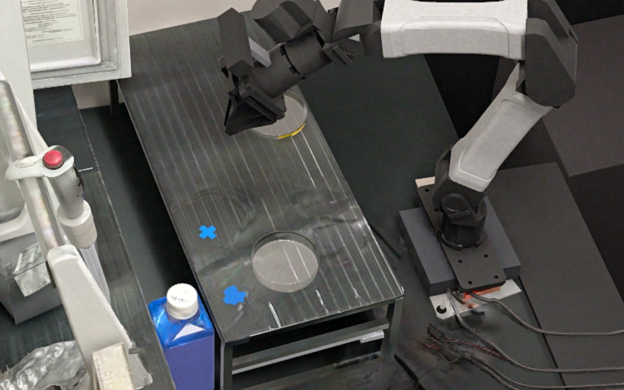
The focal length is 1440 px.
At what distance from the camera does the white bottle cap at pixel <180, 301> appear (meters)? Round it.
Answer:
Around 1.8 metres
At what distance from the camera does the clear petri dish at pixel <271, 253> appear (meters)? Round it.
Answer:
Around 1.9 metres
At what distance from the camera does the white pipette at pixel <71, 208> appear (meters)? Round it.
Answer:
Around 1.5 metres
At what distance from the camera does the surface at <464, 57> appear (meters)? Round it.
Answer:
Around 2.5 metres
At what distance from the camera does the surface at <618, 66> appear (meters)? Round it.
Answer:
Around 2.5 metres
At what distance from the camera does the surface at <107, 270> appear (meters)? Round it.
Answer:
Around 1.9 metres
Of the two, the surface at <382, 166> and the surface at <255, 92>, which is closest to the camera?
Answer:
The surface at <255, 92>
